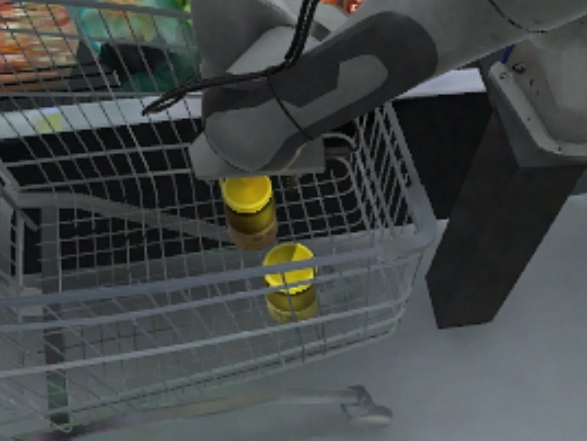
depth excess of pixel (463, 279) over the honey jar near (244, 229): 9.9 inches
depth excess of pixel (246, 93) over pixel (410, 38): 4.4 inches
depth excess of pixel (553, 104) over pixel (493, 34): 14.9 inches
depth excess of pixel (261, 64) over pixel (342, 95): 3.3 inches
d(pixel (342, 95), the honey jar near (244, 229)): 18.0 inches
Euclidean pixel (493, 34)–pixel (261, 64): 8.6 inches
